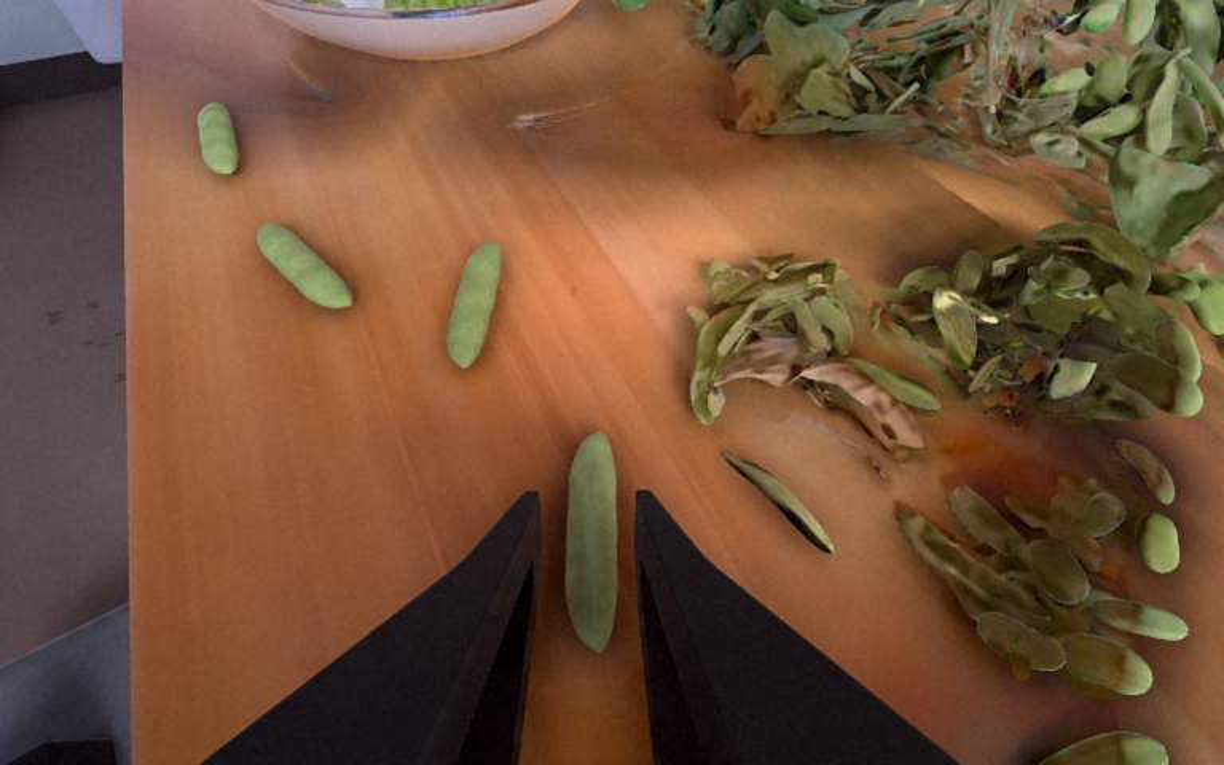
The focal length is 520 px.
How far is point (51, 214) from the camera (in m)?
1.276
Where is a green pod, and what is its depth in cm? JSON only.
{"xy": [584, 588], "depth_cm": 11.9}
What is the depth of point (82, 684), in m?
0.587
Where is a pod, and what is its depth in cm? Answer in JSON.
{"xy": [477, 306], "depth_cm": 16.6}
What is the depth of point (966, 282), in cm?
15.7
